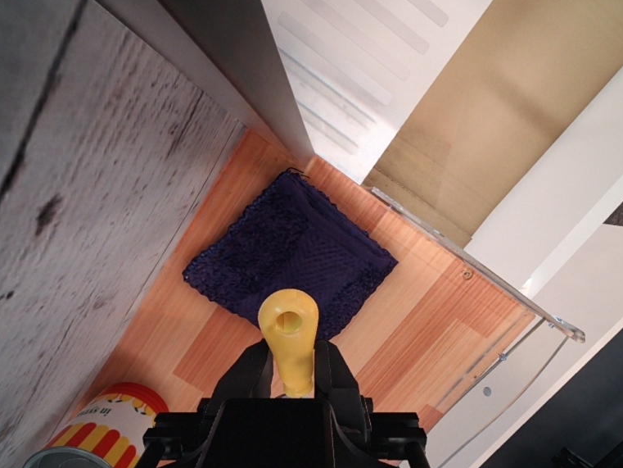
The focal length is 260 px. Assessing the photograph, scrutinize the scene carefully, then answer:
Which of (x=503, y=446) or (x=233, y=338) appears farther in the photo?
(x=503, y=446)

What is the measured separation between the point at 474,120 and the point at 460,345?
21.3cm

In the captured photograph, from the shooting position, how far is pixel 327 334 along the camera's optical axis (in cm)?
17.9

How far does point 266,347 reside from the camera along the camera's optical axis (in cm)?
12.5

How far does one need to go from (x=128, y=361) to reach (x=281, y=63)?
9.58 inches

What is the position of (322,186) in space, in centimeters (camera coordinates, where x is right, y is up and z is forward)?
(0.8, 3.2, 17.6)

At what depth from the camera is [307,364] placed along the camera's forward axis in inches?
4.83

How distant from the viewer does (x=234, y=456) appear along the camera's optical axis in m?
0.05

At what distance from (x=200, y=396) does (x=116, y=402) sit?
0.183 feet

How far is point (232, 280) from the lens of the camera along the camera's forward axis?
6.82 inches

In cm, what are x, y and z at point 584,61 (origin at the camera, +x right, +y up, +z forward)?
(25.6, 16.1, 24.2)

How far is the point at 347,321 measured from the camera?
7.30 inches

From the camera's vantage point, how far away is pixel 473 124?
0.26 metres

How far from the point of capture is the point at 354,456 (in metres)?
0.07

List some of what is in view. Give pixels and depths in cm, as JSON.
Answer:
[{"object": "dark towel", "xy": [281, 220], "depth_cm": 16.5}, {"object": "knife", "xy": [292, 349], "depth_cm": 11.8}]

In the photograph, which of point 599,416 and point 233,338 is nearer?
point 233,338

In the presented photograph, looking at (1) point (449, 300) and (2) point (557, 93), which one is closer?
(1) point (449, 300)

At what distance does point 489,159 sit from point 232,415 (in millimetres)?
312
